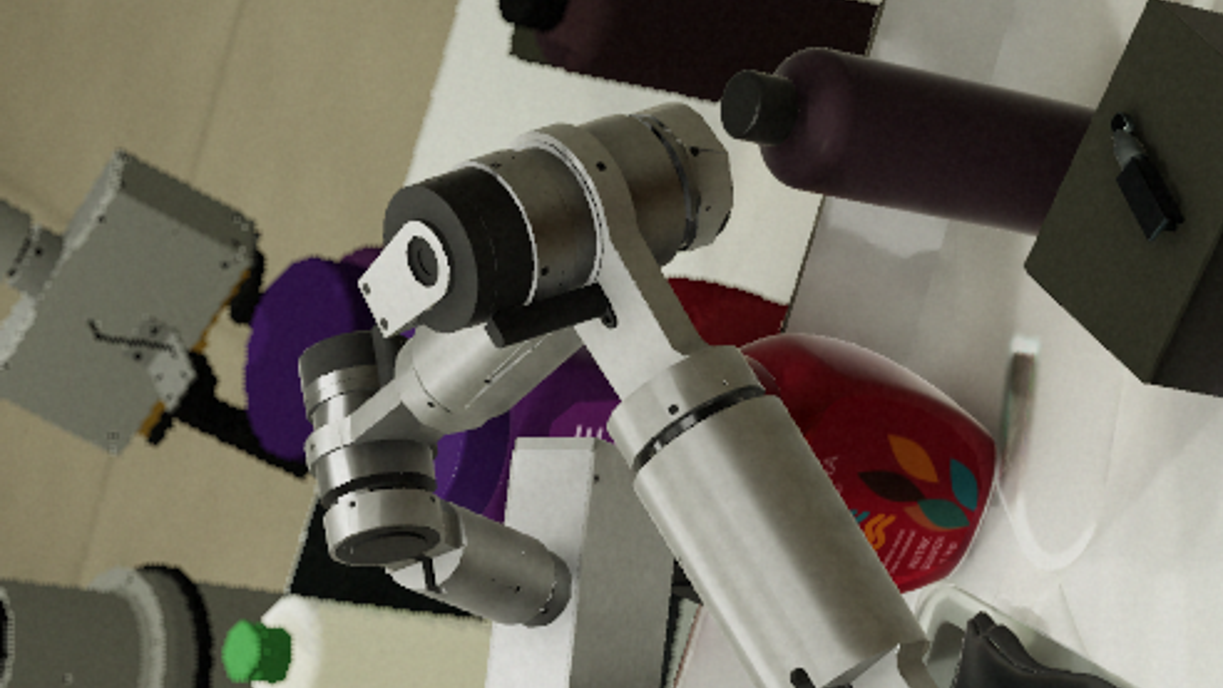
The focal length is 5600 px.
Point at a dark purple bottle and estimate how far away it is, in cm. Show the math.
Pixel: (1020, 172)
Edge pixels: (909, 211), (938, 72)
Apparent span = √((938 − 909)² + (211 − 72)²) = 142 px
Actual span ≈ 6.9 cm
Depth = focal length × actual span ÷ apparent span = 5600 × 6.9 ÷ 142 = 272.1 cm
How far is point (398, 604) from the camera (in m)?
2.815
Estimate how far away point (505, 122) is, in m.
2.751
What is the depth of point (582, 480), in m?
2.541
